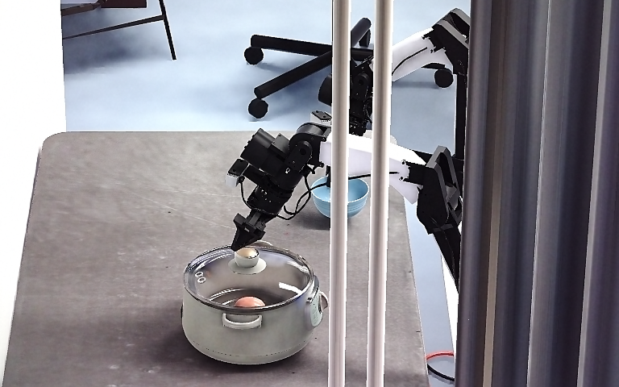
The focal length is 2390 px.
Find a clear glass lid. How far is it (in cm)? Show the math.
Pixel: (233, 290)
Edge pixels: (182, 279), (311, 279)
Size in pixels = 311 - 182 = 129 px
Real size ≈ 23.7 cm
Distance from the camera = focal length * real size / size in pixels = 2390 * 23.7 / 129 = 439.1 cm
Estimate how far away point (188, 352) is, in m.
4.41
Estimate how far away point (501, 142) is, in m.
2.82
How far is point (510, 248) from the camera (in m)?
3.02
